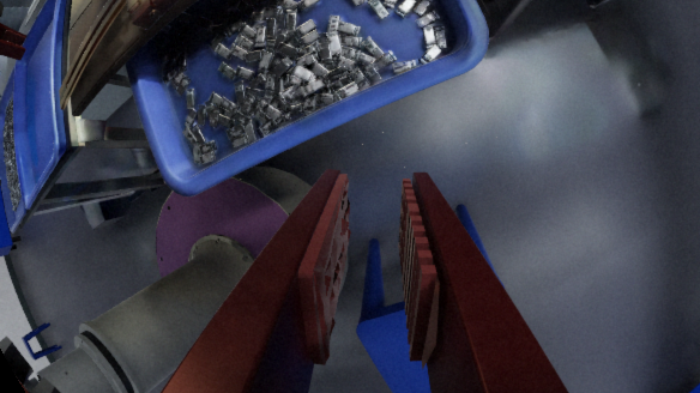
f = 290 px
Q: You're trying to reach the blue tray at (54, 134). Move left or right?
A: left
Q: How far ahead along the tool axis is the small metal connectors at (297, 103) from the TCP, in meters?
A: 0.138
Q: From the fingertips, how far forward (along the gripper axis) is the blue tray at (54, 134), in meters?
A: 0.134
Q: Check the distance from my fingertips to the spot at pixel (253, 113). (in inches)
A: 6.8
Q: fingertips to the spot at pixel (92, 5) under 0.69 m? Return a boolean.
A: true
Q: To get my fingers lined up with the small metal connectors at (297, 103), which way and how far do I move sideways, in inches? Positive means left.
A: 2.3
